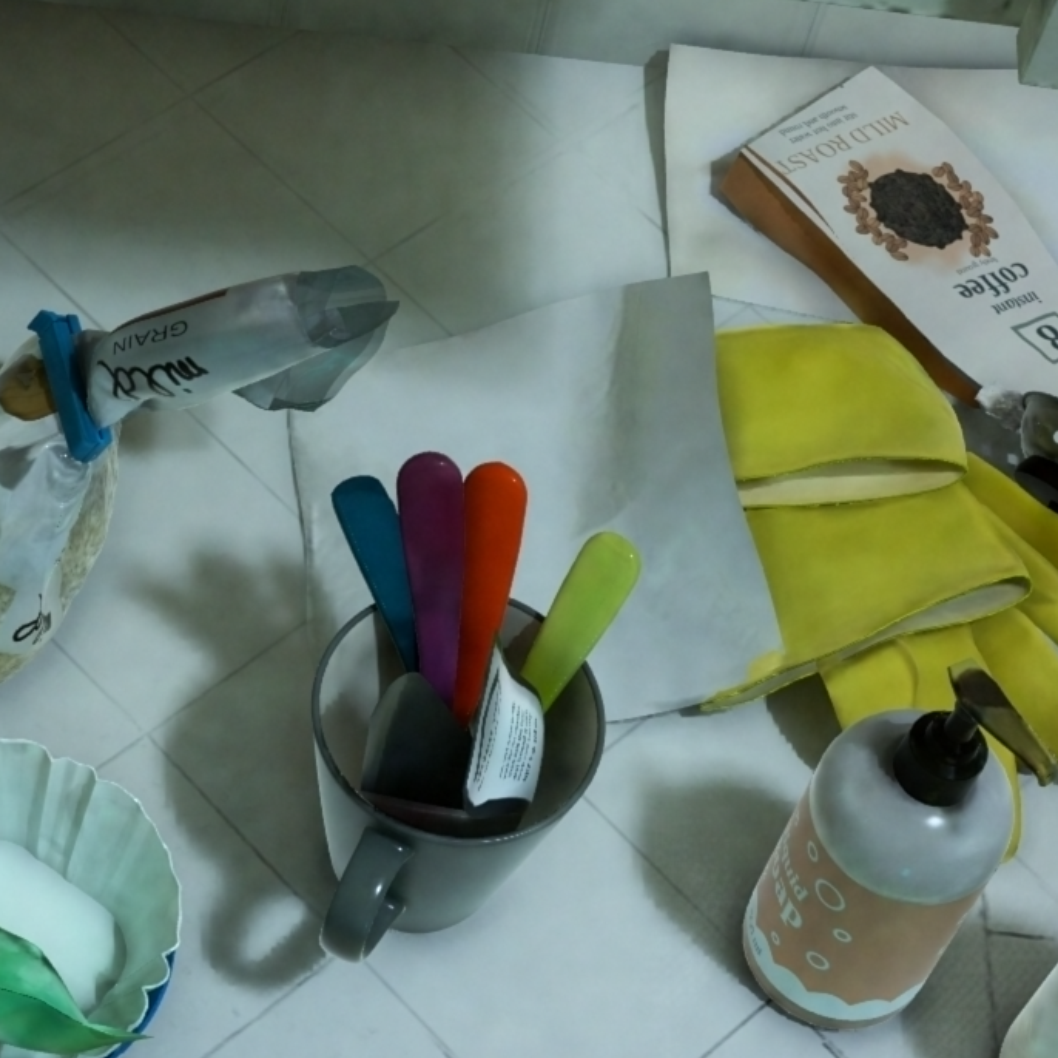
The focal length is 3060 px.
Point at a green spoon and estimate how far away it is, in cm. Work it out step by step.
Location: (577, 613)
Endpoints: (550, 605), (601, 635)
Apparent size = sqrt((601 - 550)^2 + (635 - 605)^2) = 59 px
True size: about 2.1 cm
Distance = focal length * true size / apparent size = 3060 * 2.1 / 59 = 108.9 cm
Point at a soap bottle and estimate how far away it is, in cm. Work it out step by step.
Location: (855, 836)
Endpoints: (789, 822), (962, 922)
Apparent size = sqrt((962 - 789)^2 + (922 - 822)^2) = 200 px
True size: about 6.5 cm
Distance = focal length * true size / apparent size = 3060 * 6.5 / 200 = 99.5 cm
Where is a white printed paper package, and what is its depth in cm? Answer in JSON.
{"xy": [901, 212], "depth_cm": 124.8}
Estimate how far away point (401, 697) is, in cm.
99.5
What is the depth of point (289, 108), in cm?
127.7
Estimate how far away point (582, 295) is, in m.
1.238
